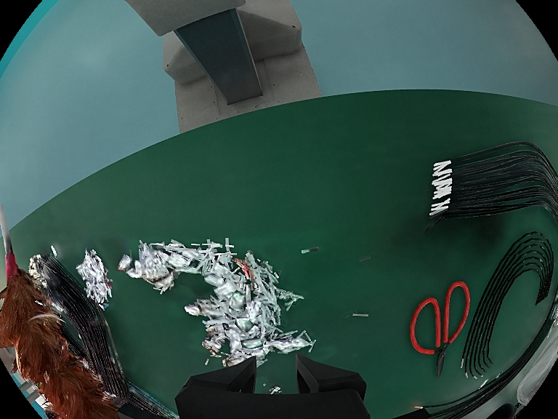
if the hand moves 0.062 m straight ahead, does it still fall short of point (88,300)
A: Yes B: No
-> B: No
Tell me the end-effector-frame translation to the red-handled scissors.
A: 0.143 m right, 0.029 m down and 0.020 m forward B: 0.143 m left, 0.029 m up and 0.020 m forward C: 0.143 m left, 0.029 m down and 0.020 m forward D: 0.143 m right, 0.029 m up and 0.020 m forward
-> D: 0.143 m right, 0.029 m up and 0.020 m forward
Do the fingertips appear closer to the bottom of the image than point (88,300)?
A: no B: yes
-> B: yes
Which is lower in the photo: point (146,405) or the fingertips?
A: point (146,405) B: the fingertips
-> A: point (146,405)
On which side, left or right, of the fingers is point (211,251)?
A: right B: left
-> B: left
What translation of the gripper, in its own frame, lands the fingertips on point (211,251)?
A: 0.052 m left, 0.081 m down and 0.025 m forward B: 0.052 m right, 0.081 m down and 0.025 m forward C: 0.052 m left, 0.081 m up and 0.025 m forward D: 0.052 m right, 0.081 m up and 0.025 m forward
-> C: 0.052 m left, 0.081 m up and 0.025 m forward
